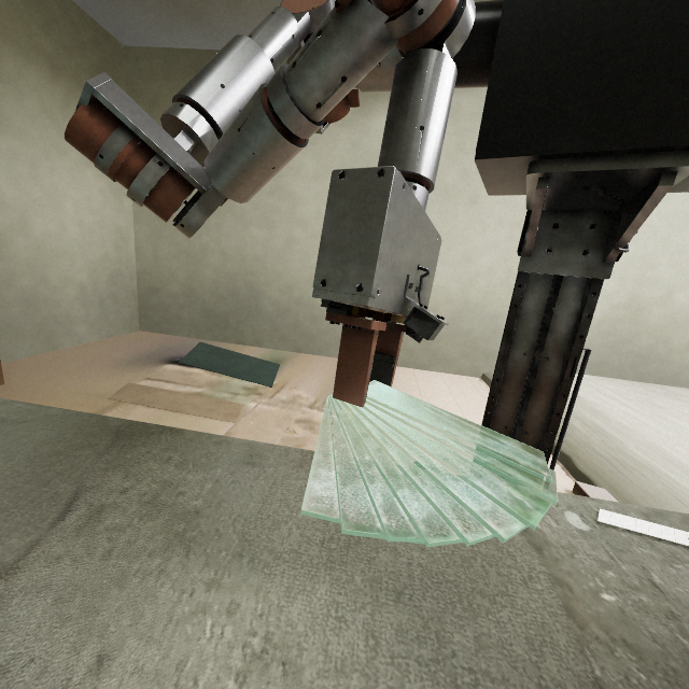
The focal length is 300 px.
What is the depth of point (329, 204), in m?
0.197
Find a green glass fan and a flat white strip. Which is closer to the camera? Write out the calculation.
Green glass fan: pixel (494, 489), depth ≈ 17.7 cm
Flat white strip: pixel (605, 514), depth ≈ 26.8 cm
Comparison: 17.7 < 26.8
Answer: green glass fan
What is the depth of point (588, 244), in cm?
52.3
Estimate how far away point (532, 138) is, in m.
0.362
